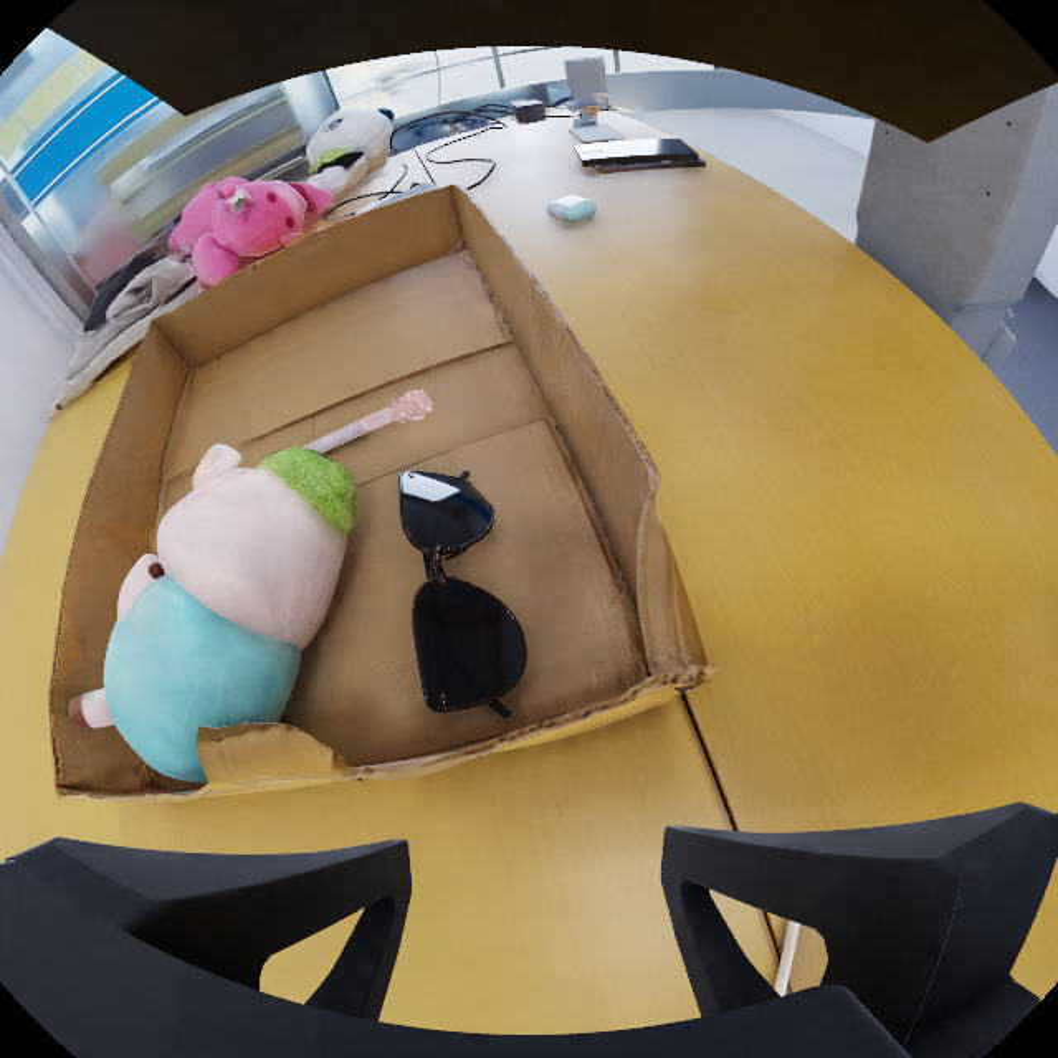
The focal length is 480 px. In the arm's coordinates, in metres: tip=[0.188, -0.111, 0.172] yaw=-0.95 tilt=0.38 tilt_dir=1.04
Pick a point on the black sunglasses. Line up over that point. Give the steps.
Black sunglasses: at (476, 624)
Spot straight below the gripper: (576, 811)
Gap right in the image ≈ -0.043 m
Gap up in the image ≈ 0.088 m
Image right, in the arm's axes = (cos(yaw), sin(yaw)) = (cos(-0.95), sin(-0.95)) = (0.582, -0.813)
Image up, in the arm's axes = (-sin(yaw), cos(yaw)) = (0.813, 0.582)
Move = gap right · image right + gap up · image up = -0.043 · (0.582, -0.813) + 0.088 · (0.813, 0.582) = (0.047, 0.086) m
Goal = tip + move = (0.188, -0.111) + (0.047, 0.086) = (0.235, -0.025) m
Distance to move = √(0.047² + 0.086²) = 0.098 m
Already lined up (within 0.02 m)? 0.098 ≥ 0.02, so no
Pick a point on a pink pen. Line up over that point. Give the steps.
Pink pen: at (419, 405)
Spot straight below the gripper: (576, 811)
Gap right in the image ≈ -0.094 m
Gap up in the image ≈ 0.240 m
Image right, in the arm's axes = (cos(yaw), sin(yaw)) = (cos(-0.95), sin(-0.95)) = (0.582, -0.813)
Image up, in the arm's axes = (-sin(yaw), cos(yaw)) = (0.813, 0.582)
Move = gap right · image right + gap up · image up = -0.094 · (0.582, -0.813) + 0.240 · (0.813, 0.582) = (0.140, 0.216) m
Goal = tip + move = (0.188, -0.111) + (0.140, 0.216) = (0.328, 0.105) m
Distance to move = √(0.140² + 0.216²) = 0.257 m
Already lined up (within 0.02 m)? 0.257 ≥ 0.02, so no
